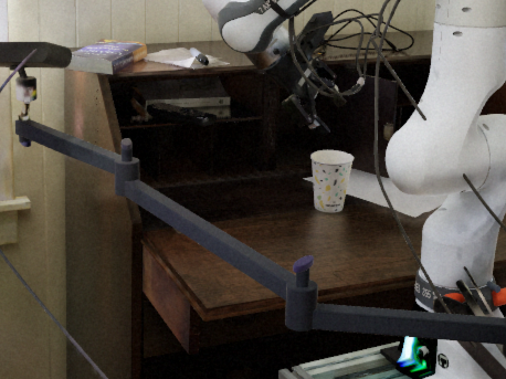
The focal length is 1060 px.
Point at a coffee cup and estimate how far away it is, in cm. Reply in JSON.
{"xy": [337, 178], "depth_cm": 216.4}
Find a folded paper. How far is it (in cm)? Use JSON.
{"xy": [179, 55], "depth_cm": 236.2}
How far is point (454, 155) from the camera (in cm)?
149.2
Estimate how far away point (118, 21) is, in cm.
246.0
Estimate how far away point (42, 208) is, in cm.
251.3
